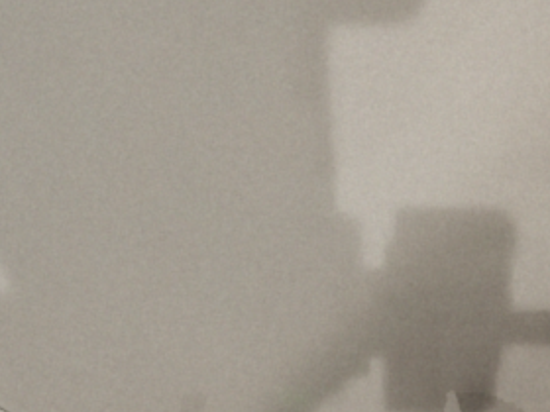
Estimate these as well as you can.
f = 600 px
1. At what distance from the camera does the spot at (295, 314) appear?
A) 29.3 centimetres B) 4.9 centimetres C) 16.2 centimetres D) 8.9 centimetres
C)
2. Depth reading at the spot at (488, 81)?
A) 6.3 centimetres B) 13.2 centimetres
B)
3. Quick check: how far is the spot at (169, 22) from the spot at (250, 269)?
A) 2.8 centimetres B) 6.3 centimetres C) 4.2 centimetres
B)
4. Quick check: how far is the spot at (385, 112) from the spot at (71, 407)?
A) 18.0 centimetres B) 12.8 centimetres
B)
5. Which is nearer to us in this shot, the spot at (327, 69) or the spot at (250, 269)?
A) the spot at (250, 269) B) the spot at (327, 69)
B)
6. Which sits closer to the camera, the spot at (71, 407) or the spot at (169, 22), in this frame?
A) the spot at (71, 407) B) the spot at (169, 22)
B)
7. Need depth of the spot at (385, 112) from the camera.
A) 2.0 centimetres B) 13.8 centimetres C) 7.3 centimetres D) 3.9 centimetres
B)
